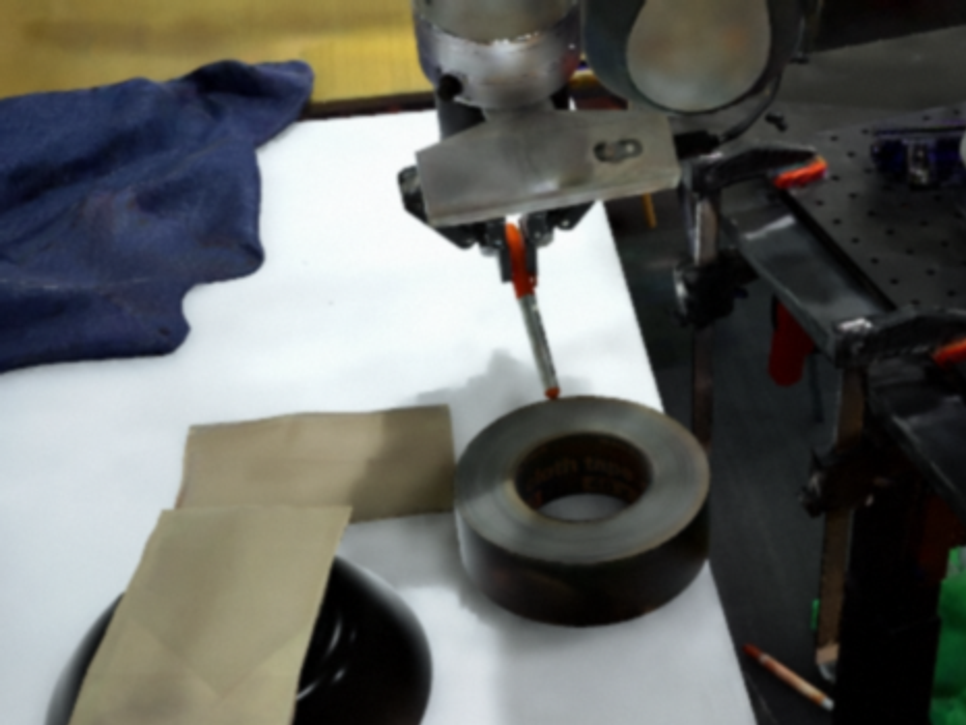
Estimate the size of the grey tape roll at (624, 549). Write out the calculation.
True size ~ 14.2 cm
Edges: (456, 511), (711, 511)
Size in the image = 711 - 456 = 255 px
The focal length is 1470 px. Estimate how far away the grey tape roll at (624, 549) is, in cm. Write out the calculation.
Distance from the camera = focal length * true size / size in the image = 1470 * 14.2 / 255 = 81.9 cm
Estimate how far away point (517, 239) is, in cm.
94.8
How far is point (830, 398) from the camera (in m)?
2.129
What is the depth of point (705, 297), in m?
1.027
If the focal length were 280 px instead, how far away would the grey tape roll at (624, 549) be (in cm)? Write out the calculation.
Distance from the camera = focal length * true size / size in the image = 280 * 14.2 / 255 = 15.6 cm
